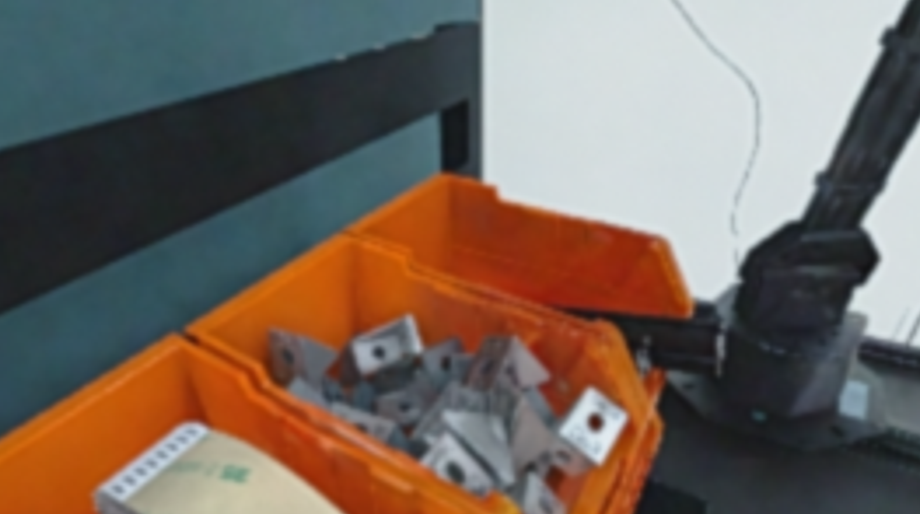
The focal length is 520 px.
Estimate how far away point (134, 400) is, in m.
0.203
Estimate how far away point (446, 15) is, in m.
0.622
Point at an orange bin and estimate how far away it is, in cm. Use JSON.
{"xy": [348, 302], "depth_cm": 29.9}
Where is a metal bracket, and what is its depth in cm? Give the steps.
Position in the image: (505, 361)
Endpoints: (468, 365), (542, 365)
Span in pixels = 542 - 468 = 74 px
Real span: about 3.2 cm
Depth = focal length * real span / span in pixels = 520 * 3.2 / 74 = 22.5 cm
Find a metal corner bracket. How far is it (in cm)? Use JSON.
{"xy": [313, 358], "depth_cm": 24.7}
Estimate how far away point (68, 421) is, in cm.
18.4
